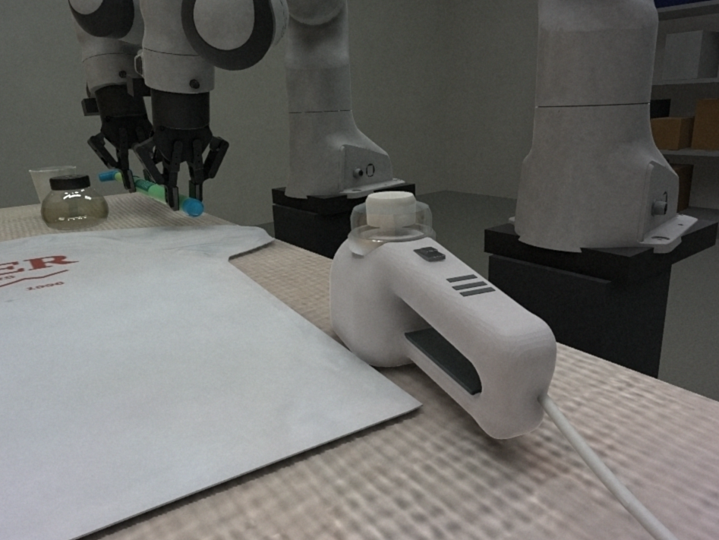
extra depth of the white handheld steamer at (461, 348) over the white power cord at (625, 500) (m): 0.075
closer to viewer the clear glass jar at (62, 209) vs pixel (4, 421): pixel (4, 421)
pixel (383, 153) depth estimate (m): 0.984
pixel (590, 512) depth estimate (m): 0.235
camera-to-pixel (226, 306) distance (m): 0.478
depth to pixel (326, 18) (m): 0.871
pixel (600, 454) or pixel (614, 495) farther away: pixel (600, 454)
